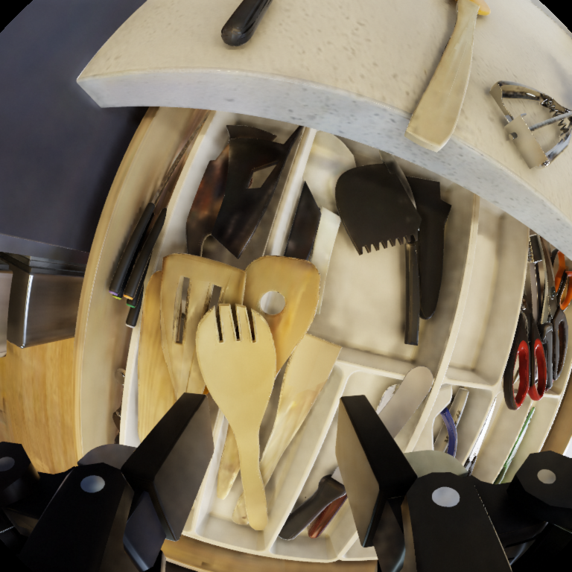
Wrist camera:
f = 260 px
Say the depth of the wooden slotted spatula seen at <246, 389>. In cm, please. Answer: 19.6
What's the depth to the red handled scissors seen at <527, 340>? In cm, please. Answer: 21.1
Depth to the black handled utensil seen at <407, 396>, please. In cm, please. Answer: 20.3
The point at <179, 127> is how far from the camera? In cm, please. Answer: 21.2
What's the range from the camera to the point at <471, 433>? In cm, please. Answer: 21.7
